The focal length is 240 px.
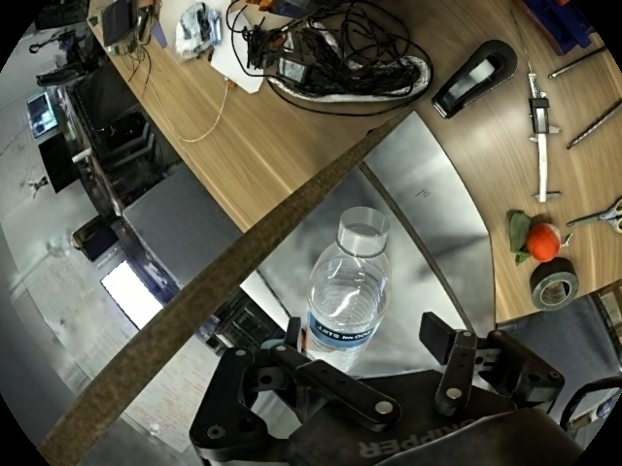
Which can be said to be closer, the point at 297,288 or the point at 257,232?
the point at 257,232

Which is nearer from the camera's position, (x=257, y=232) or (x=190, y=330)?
(x=190, y=330)

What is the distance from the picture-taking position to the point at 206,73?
52.7 centimetres

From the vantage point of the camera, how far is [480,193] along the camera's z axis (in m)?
0.381

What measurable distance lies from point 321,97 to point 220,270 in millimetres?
451

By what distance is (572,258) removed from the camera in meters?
0.304

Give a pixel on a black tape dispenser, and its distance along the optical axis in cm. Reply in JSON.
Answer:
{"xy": [460, 89], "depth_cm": 26.7}

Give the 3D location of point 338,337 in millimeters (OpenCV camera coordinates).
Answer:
(21, 78, 168)

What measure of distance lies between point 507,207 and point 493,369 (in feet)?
1.350

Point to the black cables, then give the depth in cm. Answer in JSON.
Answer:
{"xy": [369, 86], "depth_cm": 36.2}

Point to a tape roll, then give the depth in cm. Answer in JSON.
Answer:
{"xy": [546, 299], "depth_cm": 35.6}

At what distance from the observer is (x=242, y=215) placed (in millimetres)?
810

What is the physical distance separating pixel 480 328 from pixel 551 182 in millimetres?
308

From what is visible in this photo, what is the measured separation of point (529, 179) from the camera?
0.307 meters

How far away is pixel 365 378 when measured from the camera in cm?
8.3

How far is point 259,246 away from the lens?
0.292ft

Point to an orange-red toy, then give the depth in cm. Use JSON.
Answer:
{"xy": [536, 240], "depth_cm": 30.3}

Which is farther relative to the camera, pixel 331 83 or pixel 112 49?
pixel 112 49

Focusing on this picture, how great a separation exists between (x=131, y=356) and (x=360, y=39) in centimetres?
49.5

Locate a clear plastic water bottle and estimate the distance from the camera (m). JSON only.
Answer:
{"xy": [335, 330], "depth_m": 0.163}

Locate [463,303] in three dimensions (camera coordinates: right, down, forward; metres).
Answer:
(0.248, 0.115, 0.328)

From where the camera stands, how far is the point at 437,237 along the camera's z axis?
1.541 ft
